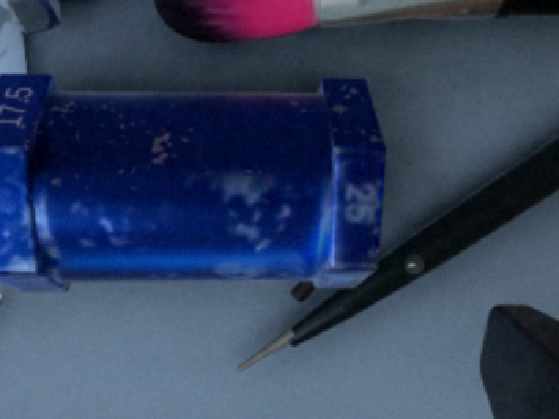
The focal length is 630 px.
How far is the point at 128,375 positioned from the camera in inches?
6.21

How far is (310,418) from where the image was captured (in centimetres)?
16.4

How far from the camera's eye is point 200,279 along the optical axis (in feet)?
0.399

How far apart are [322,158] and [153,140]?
29 millimetres

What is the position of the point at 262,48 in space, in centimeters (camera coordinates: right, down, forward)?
(-0.4, -3.5, 14.1)

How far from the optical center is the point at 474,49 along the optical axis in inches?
5.71

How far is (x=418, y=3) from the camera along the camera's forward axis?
13.1cm

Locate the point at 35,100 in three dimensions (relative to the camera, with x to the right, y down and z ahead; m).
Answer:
(-0.044, -0.020, 0.113)

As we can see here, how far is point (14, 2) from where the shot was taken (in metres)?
0.117

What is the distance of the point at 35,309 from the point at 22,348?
0.011m

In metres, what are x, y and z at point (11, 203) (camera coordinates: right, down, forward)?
(-0.046, -0.001, 0.106)

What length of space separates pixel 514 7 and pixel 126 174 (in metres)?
0.085

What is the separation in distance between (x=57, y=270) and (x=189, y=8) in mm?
59

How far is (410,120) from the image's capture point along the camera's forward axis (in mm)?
148

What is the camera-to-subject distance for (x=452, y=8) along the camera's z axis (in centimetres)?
13.2

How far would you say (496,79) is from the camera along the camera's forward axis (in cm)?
14.7
